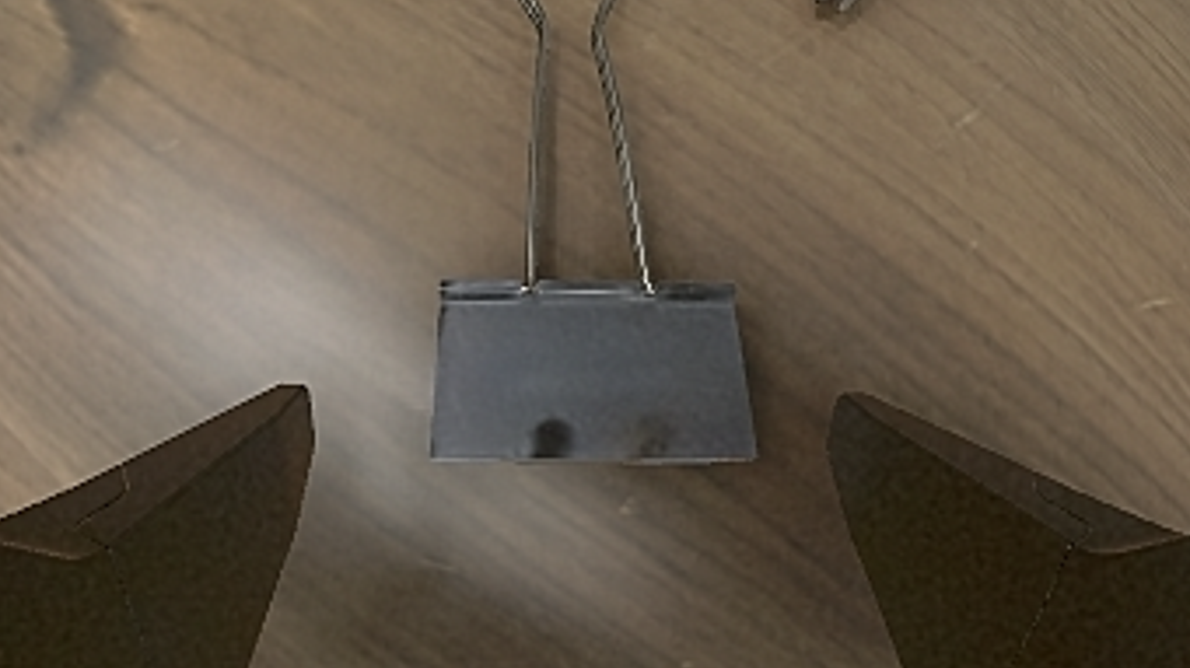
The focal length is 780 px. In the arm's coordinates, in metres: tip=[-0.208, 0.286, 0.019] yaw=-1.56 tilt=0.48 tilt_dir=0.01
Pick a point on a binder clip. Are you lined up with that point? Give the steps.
Binder clip: pixel (568, 407)
Spot straight below the gripper: (573, 423)
Offset right in the picture ≈ -0.001 m
Offset up in the picture ≈ 0.003 m
Picture right, in the arm's axes = (cos(yaw), sin(yaw)) = (cos(-1.56), sin(-1.56)) = (0.011, -1.000)
Picture up, in the arm's axes = (-sin(yaw), cos(yaw)) = (1.000, 0.011)
Move = offset right × picture right + offset up × picture up = -0.001 × (0.011, -1.000) + 0.003 × (1.000, 0.011) = (0.003, 0.001) m
New position = tip + move = (-0.208, 0.286) + (0.003, 0.001) = (-0.205, 0.287) m
Length of the move = √(0.003² + 0.001²) = 0.003 m
Lined up (within 0.02 m)? 0.003 < 0.02, so yes
